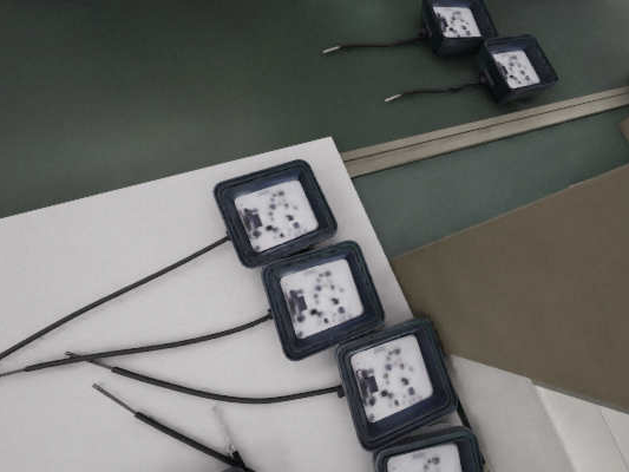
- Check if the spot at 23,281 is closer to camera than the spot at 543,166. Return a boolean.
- True
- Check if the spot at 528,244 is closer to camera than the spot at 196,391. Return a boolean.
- True
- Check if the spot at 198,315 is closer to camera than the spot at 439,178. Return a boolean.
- True
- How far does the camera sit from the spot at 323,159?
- 390 mm.
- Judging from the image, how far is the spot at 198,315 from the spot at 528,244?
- I get 321 mm.
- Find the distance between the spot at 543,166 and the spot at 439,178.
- Approximately 204 mm.
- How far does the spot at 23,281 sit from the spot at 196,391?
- That's roughly 220 mm.
